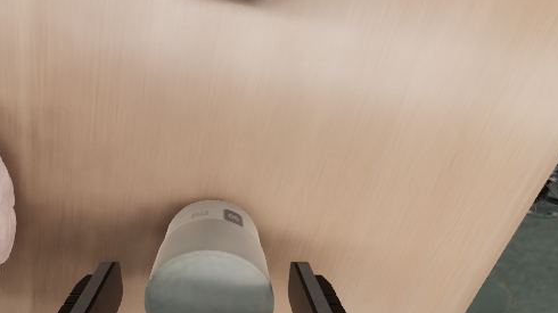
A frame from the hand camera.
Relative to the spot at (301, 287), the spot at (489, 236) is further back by 7.2 centimetres.
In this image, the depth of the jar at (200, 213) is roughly 12.3 centimetres.
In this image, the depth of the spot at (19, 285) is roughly 12.9 centimetres.
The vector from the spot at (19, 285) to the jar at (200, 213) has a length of 13.0 centimetres.
